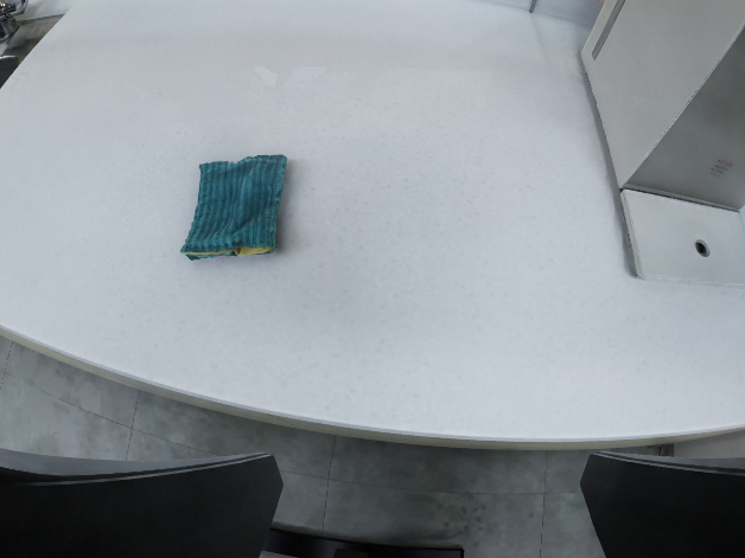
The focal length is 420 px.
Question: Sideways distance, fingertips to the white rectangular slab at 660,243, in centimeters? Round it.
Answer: I'd say 23 centimeters to the right.

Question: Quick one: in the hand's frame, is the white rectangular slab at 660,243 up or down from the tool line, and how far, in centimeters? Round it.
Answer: The gripper should go 5 centimeters down.

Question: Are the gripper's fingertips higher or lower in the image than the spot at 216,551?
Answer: In the image, the gripper's fingertips appear higher than the spot at 216,551.

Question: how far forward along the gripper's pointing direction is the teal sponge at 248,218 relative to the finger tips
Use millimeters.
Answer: 250 millimeters from the fingertips.

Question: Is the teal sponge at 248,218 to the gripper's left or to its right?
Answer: Left, as far as I can tell.

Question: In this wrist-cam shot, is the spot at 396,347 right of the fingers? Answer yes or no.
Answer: no

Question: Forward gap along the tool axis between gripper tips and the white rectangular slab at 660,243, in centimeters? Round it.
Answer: 29 centimeters ahead.

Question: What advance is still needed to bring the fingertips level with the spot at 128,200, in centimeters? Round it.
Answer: The spot at 128,200 is 27 centimeters ahead.

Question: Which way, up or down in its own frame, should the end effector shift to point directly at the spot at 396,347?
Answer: Go down.

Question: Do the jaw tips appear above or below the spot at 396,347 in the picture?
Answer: In the picture, the jaw tips are below the spot at 396,347.

